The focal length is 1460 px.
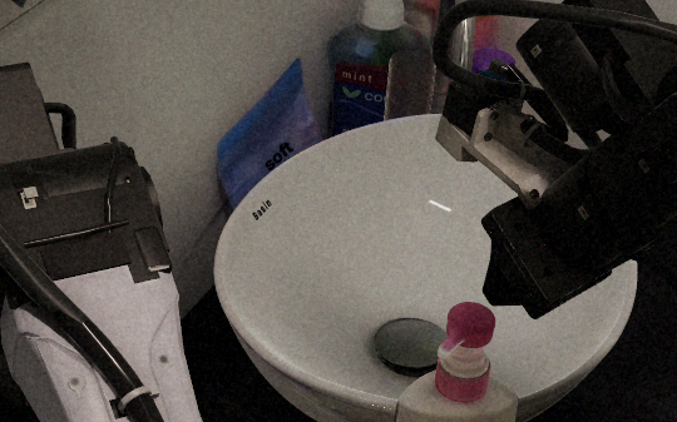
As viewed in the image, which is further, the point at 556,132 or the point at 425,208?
the point at 425,208

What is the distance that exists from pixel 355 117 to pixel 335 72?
0.174 feet

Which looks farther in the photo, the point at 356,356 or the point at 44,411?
the point at 356,356

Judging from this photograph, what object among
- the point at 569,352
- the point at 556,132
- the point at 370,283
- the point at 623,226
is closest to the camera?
the point at 623,226

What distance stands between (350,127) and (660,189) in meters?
0.728

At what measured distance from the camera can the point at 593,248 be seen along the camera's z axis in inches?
32.65

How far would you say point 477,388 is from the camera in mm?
979

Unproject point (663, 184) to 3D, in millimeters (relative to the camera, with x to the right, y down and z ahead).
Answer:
(171, -14, 768)

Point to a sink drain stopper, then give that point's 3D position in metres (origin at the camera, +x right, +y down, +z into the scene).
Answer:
(413, 333), at (0.066, 0.109, 1.291)

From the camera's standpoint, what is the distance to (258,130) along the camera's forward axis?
133.0cm

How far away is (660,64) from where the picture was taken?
77.1 centimetres

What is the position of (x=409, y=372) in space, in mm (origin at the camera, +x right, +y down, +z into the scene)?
(61, 140, 1264)

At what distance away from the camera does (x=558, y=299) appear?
2.772 feet

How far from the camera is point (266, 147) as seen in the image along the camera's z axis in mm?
1347

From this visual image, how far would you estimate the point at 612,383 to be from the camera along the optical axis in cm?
129.7

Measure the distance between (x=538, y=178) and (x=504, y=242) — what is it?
0.048m

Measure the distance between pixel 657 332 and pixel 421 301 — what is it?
22.4 centimetres

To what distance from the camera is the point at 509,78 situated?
2.862 ft
